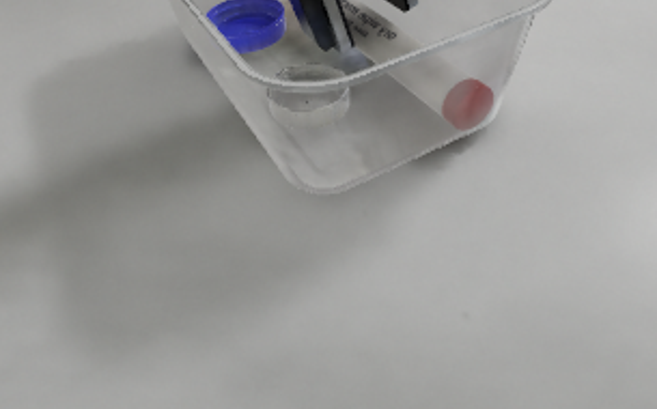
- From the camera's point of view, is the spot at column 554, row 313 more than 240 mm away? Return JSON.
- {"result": false}
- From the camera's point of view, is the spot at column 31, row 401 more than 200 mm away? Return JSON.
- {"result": false}
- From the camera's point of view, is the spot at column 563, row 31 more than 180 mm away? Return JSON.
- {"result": true}
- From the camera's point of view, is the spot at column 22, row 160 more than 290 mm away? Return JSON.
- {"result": false}
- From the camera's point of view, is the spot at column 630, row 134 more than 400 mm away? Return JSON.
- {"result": false}
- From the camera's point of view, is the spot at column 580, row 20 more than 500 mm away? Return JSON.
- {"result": false}
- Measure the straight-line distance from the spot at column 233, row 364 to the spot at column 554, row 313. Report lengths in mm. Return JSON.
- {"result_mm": 84}
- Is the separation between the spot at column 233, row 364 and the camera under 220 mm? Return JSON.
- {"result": true}
